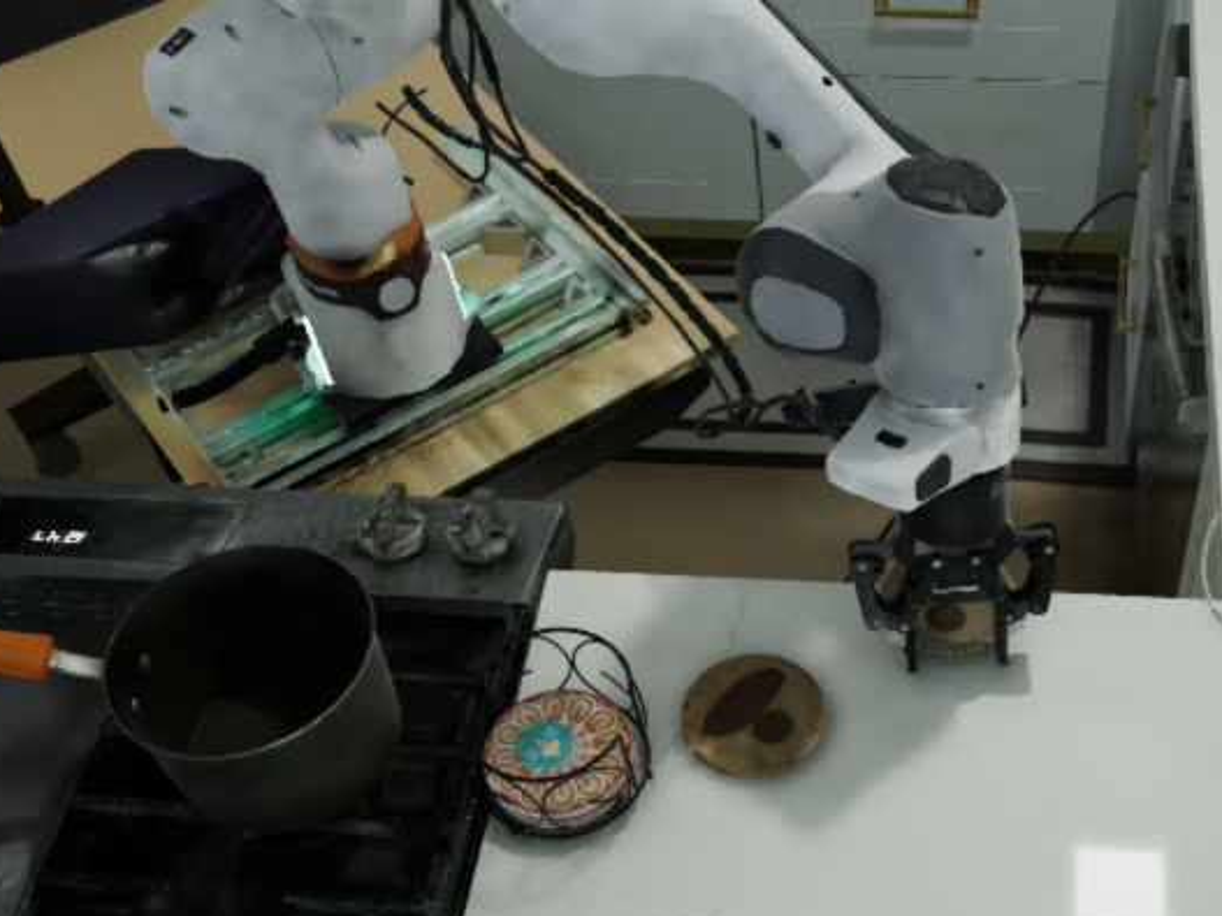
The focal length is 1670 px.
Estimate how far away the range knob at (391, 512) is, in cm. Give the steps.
Actual size ≈ 5.9 cm
Opposite edges: (391, 482), (391, 558)
Size in pixels = 558 − 482 = 76 px
Depth = focal length × actual size ÷ size in pixels = 1670 × 5.9 ÷ 76 = 129.6 cm
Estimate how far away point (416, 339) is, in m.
1.556
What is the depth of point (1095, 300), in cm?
271.5
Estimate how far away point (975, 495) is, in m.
1.049
